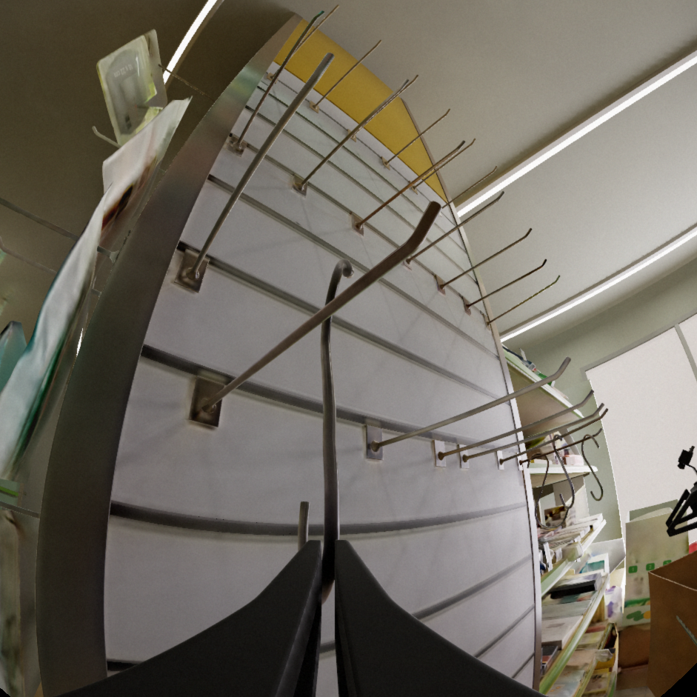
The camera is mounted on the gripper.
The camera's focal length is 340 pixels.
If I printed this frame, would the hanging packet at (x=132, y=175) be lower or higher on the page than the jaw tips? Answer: Higher
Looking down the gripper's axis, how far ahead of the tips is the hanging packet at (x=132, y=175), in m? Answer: 0.197 m
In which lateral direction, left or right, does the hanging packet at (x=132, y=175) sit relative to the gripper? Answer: Left
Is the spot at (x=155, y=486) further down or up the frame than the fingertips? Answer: Up
